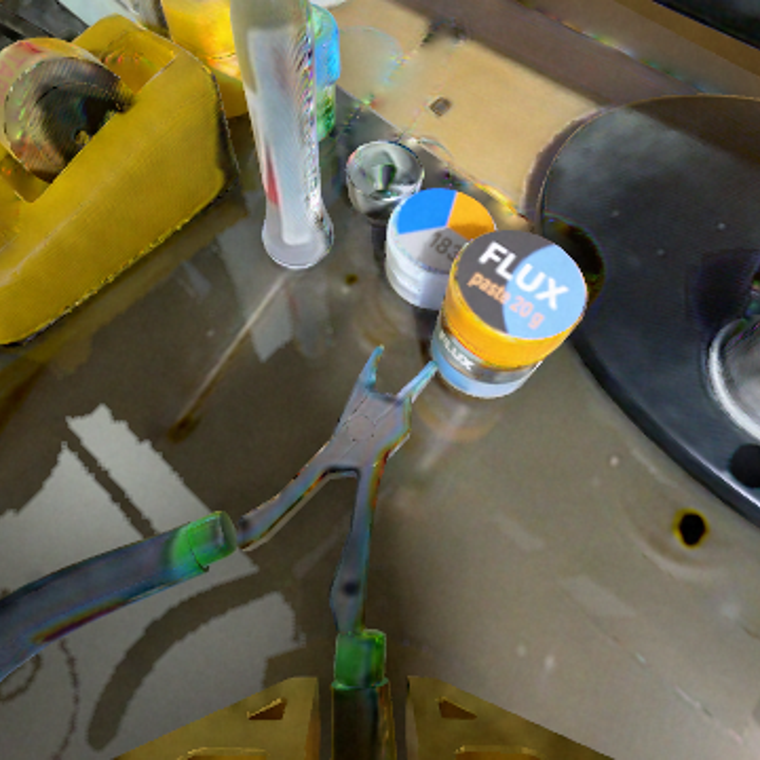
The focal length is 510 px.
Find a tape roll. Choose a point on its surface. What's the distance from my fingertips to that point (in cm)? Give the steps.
Where the fingertips would meet: at (362, 696), depth ≈ 8.4 cm
Tape roll: at (74, 102), depth ≈ 15.1 cm
Forward = object depth - fingertip depth = 15.1 - 8.4 = 6.7 cm
Right of the fingertips ≈ -8.4 cm
Down from the fingertips ≈ -13.4 cm
Total distance = √(forward² + right² + down²) = √(6.7² + (-8.4)² + (-13.4)²) = 17.2 cm
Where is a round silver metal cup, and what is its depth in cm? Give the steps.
Position in the image: (374, 161)
Opposite edges: (353, 204), (409, 148)
Size in the image = √((409 - 353)² + (204 - 148)²) = 79 px
True size ≈ 2.7 cm
Depth = focal length × true size / size in the image = 510 × 2.7 / 79 = 17.4 cm
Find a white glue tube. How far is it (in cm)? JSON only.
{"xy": [273, 47], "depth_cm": 10.9}
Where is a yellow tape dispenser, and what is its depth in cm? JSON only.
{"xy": [161, 174], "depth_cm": 16.7}
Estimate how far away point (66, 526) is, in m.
0.138
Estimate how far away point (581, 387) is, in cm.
15.7
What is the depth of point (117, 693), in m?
0.123
